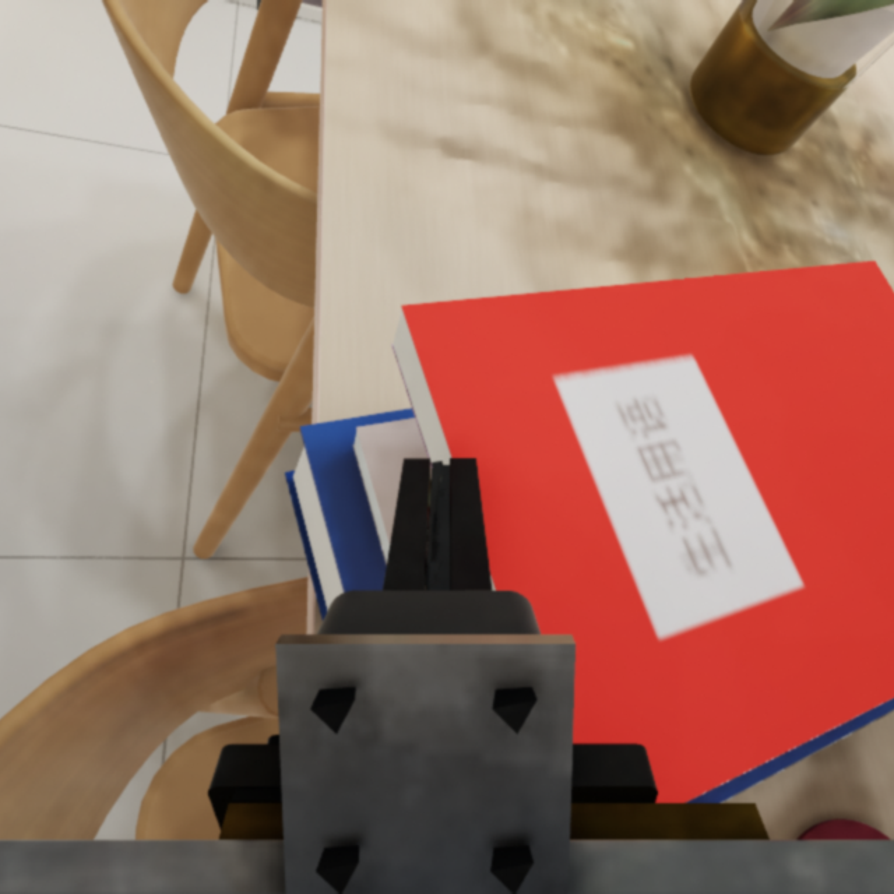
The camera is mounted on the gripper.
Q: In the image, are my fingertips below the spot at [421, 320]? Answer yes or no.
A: yes
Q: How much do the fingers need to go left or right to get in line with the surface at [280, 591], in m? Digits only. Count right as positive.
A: -0.077
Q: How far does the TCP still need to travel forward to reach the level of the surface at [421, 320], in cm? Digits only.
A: 4.6
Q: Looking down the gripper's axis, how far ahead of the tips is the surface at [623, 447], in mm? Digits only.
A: 30
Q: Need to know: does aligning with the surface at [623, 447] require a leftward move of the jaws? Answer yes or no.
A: no
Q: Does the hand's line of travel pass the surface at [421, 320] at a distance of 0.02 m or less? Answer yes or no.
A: no
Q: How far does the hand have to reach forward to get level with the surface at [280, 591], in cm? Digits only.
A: 9.1
